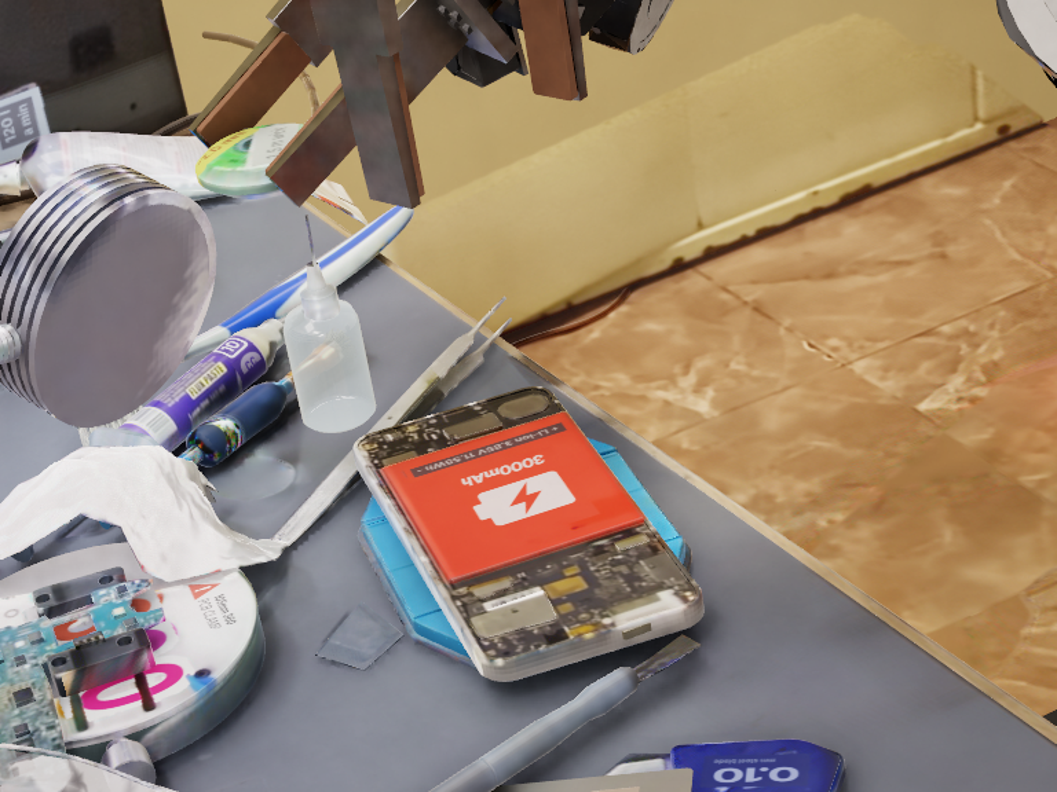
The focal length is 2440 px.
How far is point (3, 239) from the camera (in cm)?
104.3
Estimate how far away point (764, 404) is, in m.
2.267
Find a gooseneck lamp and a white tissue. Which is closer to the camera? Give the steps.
Gooseneck lamp: at (119, 334), depth ≈ 61.2 cm
White tissue: at (141, 503), depth ≈ 77.7 cm
Comparison: 61.2 < 77.7
Answer: gooseneck lamp
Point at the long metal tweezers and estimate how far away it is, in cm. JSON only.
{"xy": [430, 380], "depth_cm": 88.4}
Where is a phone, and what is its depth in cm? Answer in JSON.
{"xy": [531, 571], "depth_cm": 75.5}
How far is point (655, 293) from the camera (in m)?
2.489
